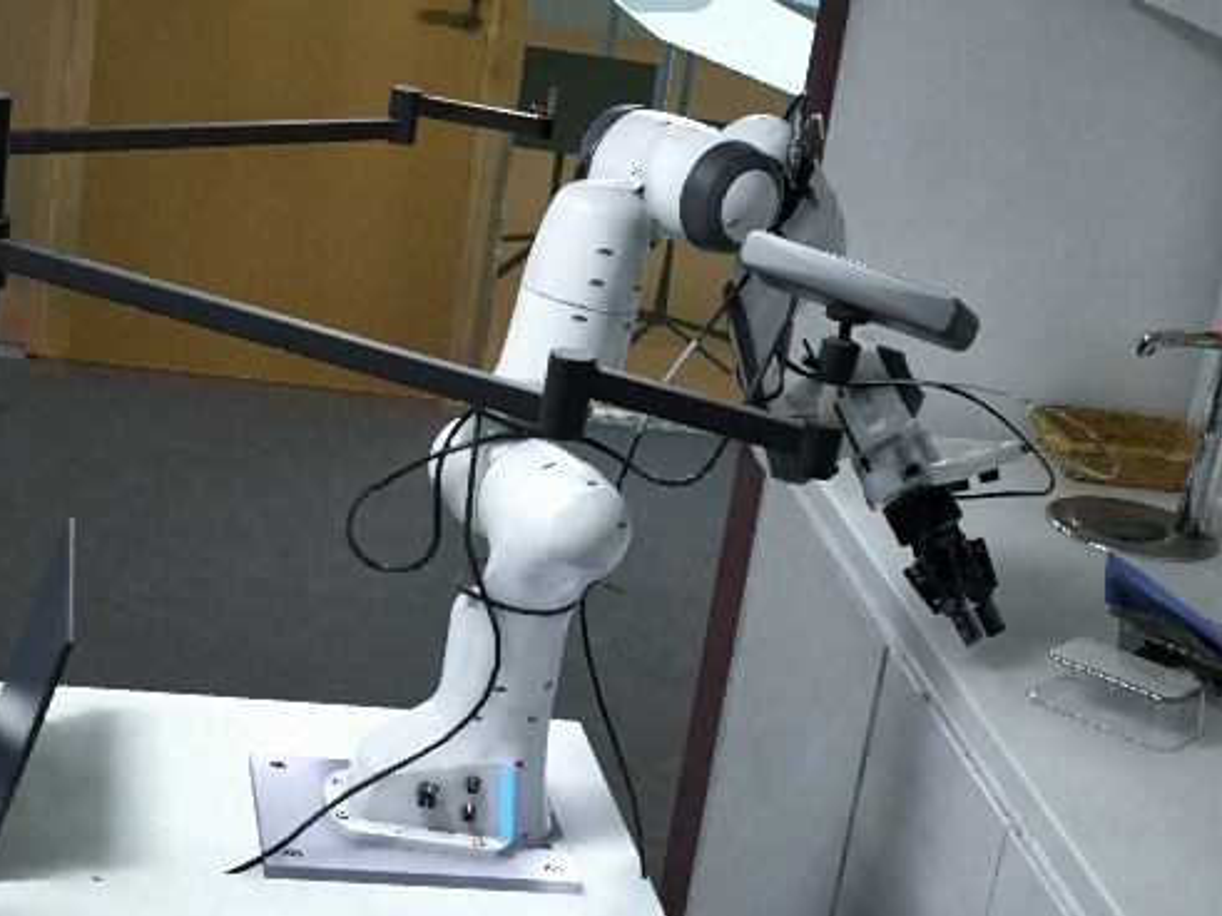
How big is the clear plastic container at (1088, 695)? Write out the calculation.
Actual size ≈ 17.2 cm
Edges: (1042, 664), (1201, 725)
Apparent size = √((1201 − 1042)² + (725 − 664)²) = 170 px
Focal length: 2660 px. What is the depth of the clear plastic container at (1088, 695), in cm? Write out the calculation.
Depth = focal length × actual size / apparent size = 2660 × 17.2 / 170 = 269.1 cm
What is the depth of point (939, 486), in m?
2.80
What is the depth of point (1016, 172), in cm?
348.8
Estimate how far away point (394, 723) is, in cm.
257.6
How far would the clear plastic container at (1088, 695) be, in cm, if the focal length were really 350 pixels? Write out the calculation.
Depth = focal length × actual size / apparent size = 350 × 17.2 / 170 = 35.4 cm
